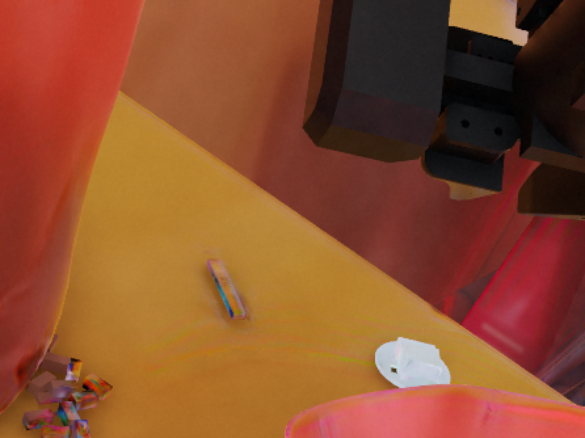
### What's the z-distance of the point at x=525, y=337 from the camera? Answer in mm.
It's 1515 mm away.

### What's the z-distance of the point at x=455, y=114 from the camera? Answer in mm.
It's 495 mm away.

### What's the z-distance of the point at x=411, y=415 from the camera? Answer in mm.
It's 492 mm away.

